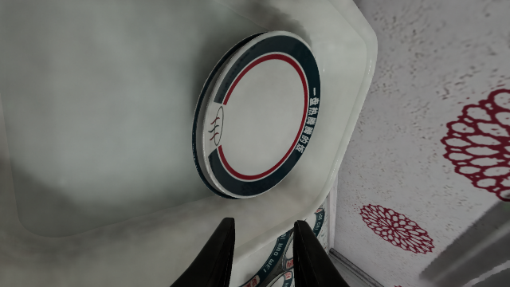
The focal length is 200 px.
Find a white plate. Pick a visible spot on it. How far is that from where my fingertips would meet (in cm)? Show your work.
Where the fingertips would meet: at (264, 231), depth ≈ 9.7 cm
White plate: at (241, 115), depth ≈ 19.3 cm
Ahead = object depth - fingertip depth = 19.3 - 9.7 = 9.6 cm
Right of the fingertips ≈ -1.8 cm
Down from the fingertips ≈ -7.1 cm
Total distance = √(ahead² + right² + down²) = √(9.6² + (-1.8)² + (-7.1)²) = 12.1 cm
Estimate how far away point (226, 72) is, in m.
0.148
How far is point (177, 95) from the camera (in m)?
0.162
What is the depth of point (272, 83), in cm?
20.7
